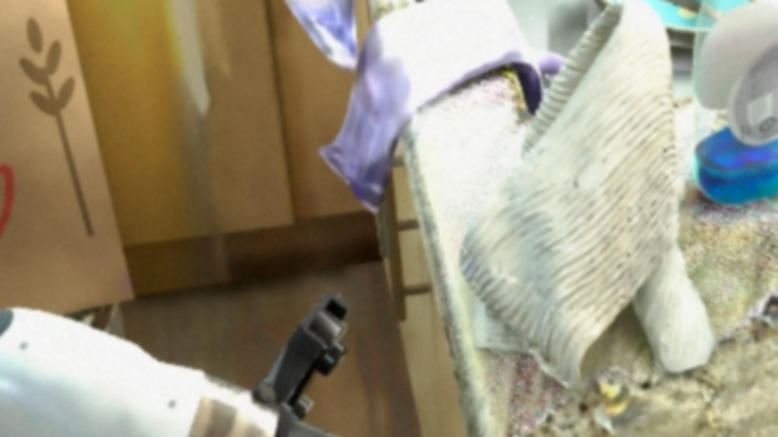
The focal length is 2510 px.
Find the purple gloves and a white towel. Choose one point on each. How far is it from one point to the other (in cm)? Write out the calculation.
Purple gloves: pixel (443, 33), depth ~ 192.1 cm
White towel: pixel (528, 266), depth ~ 160.0 cm
Offset in the image plane ~ 16.8 cm
Depth offset = 192.1 - 160.0 = 32.1 cm
Distance = sqrt(offset in the image plane**2 + depth offset**2) = sqrt(16.8**2 + 32.1**2) = 36.2 cm
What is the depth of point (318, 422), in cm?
286.0
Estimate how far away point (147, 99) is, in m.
2.845
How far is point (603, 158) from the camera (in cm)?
158.0
